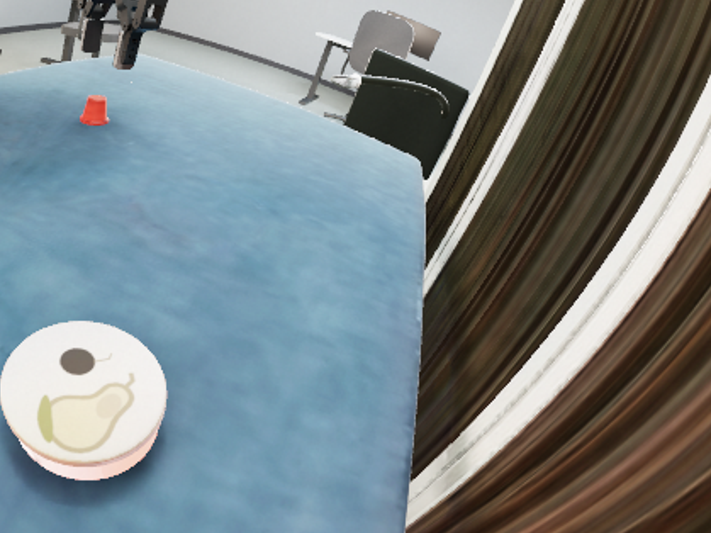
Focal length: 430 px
(1) The spot at pixel (x=277, y=403) is how far from the camera?
Solution: 204 mm.
(2) The spot at pixel (x=199, y=206) and the spot at pixel (x=328, y=513): which is further from the camera?
Solution: The spot at pixel (x=199, y=206).
(3) Along the optical axis, what's the offset from the spot at pixel (x=106, y=479) to the spot at pixel (x=291, y=313)?
Solution: 132 mm.
(4) Range to the spot at pixel (x=156, y=520)?
Solution: 130 mm.
(5) how about the spot at pixel (x=694, y=301), is it farther than 200 mm from the camera
Solution: Yes.
(6) Distance, the spot at pixel (x=277, y=403) to the spot at pixel (x=328, y=513)?
Solution: 62 mm.
